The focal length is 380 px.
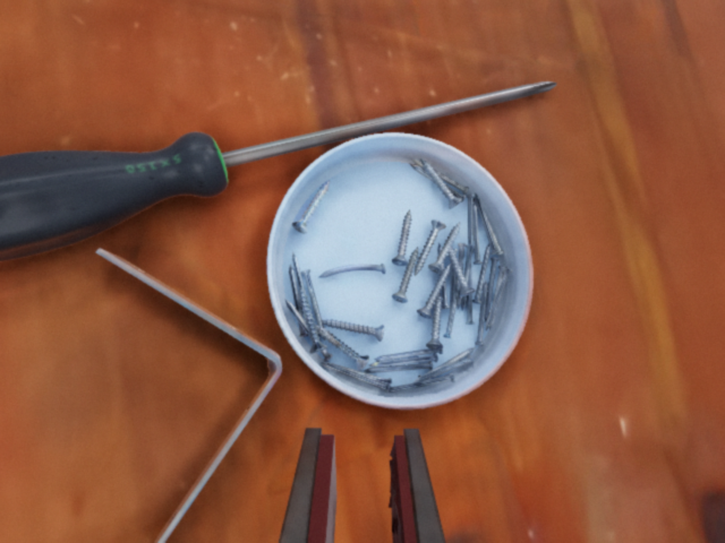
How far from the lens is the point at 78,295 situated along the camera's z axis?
12.1cm

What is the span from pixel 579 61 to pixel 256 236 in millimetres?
169

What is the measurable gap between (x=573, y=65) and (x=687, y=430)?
170mm

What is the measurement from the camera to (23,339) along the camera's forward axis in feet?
0.381

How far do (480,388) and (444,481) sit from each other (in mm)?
36

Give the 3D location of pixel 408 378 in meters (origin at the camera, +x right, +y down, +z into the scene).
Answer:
(0.017, 0.039, 0.139)

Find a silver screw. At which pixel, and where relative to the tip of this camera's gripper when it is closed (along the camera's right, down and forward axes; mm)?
(410, 268), offset (18, -47, 52)

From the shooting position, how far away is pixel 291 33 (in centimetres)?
14.9

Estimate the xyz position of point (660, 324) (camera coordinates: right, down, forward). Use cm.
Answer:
(13.2, 2.3, 16.9)

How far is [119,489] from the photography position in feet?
0.382

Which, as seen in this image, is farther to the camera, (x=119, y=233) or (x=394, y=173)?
(x=394, y=173)

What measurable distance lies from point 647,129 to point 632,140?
0.038 ft

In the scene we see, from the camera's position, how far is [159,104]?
0.441 feet

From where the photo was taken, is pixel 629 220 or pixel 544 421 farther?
pixel 629 220

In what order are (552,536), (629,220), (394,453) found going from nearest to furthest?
(394,453), (552,536), (629,220)

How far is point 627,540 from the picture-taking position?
0.151 metres

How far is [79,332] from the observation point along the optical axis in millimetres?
120

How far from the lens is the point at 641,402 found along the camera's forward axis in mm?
161
